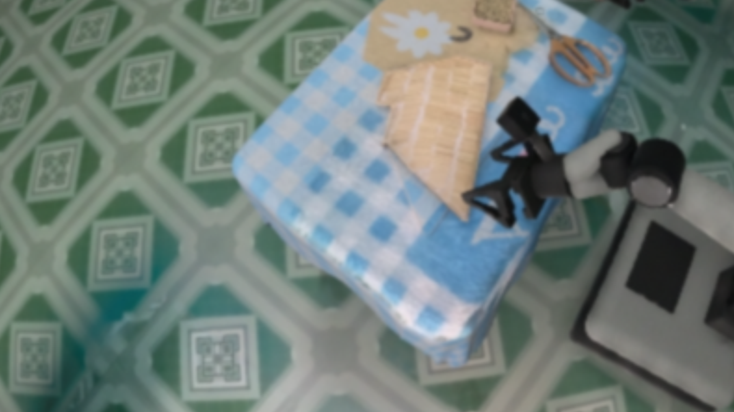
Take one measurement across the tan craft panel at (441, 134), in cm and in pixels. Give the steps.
Actual span ≈ 15.9 cm
Edges: (386, 125), (481, 141)
Apparent span = sqrt((481 - 386)^2 + (141 - 125)^2) = 96 px
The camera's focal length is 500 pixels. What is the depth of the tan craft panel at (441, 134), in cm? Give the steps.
Distance from the camera = focal length * actual span / apparent span = 500 * 15.9 / 96 = 82.8 cm
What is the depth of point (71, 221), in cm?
131.7
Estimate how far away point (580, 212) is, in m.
1.40
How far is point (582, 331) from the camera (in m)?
1.14
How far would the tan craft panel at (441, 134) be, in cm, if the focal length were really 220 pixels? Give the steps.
Distance from the camera = focal length * actual span / apparent span = 220 * 15.9 / 96 = 36.4 cm
